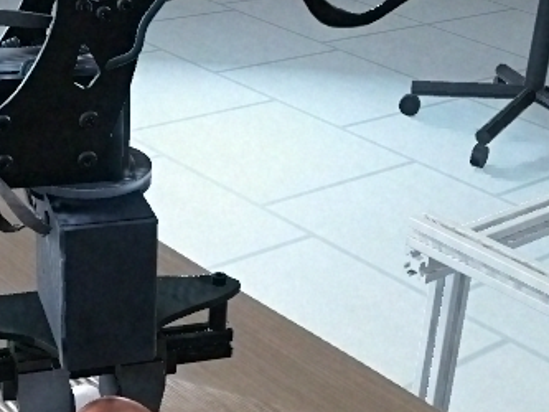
camera range gap the spot at x=421, y=280 over the spot at x=256, y=355: 18.4 cm
the spot at x=300, y=366 vs the spot at x=12, y=312 closest: The spot at x=12, y=312
real distance the spot at x=483, y=256 to the spot at x=12, y=312: 38.7 cm
depth at the spot at x=7, y=379: 37.5 cm
depth reading for the spot at x=483, y=256: 69.6 cm
